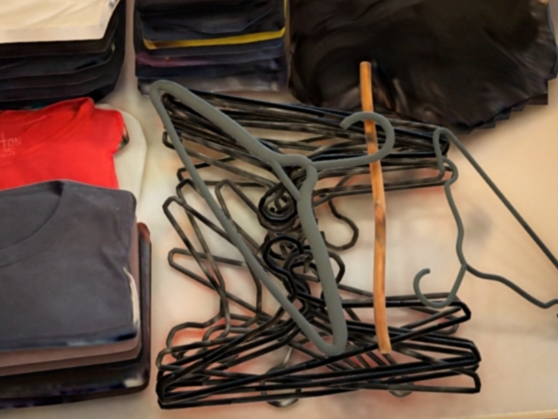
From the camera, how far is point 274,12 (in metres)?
1.41

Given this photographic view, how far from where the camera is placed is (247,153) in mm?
1427

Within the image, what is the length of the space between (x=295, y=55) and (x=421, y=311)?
361 mm

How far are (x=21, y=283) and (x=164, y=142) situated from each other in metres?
0.30

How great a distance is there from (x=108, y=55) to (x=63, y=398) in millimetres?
432

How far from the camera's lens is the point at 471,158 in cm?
136.3

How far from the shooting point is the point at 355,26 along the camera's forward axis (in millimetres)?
1395

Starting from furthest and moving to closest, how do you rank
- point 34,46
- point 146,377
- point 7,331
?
point 34,46 → point 146,377 → point 7,331

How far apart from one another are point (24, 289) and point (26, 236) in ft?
0.21

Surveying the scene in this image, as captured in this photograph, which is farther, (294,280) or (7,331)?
(294,280)

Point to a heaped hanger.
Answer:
[327, 116]

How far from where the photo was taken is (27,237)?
123.1cm

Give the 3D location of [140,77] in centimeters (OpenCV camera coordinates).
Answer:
(-17.7, -16.9, 147.0)

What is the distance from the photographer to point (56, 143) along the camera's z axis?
1.43m

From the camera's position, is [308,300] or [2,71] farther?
[2,71]

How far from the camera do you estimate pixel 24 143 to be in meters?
1.44

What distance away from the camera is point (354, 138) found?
140.4 centimetres

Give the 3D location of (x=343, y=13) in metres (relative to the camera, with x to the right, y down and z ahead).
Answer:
(0.079, -0.241, 1.419)
